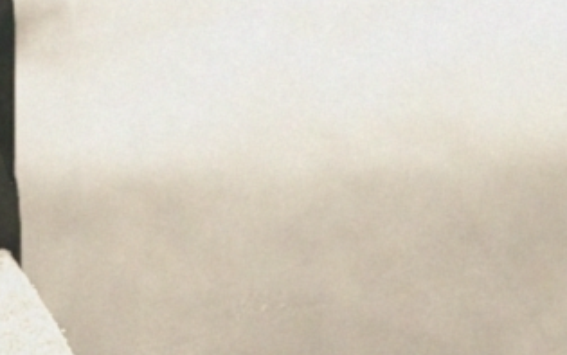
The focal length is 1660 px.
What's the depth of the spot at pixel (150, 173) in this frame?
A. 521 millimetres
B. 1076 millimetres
A
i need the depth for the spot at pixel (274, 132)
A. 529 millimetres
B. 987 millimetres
A
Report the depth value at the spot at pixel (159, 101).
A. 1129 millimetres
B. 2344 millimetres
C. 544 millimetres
C
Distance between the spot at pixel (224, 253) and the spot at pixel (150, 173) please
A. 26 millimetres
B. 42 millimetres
B
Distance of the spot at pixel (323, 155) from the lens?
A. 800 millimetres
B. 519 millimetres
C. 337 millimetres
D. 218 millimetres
B
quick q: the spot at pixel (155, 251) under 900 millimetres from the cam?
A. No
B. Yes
B
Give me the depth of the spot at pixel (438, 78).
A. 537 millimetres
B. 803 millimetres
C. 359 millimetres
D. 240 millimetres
A
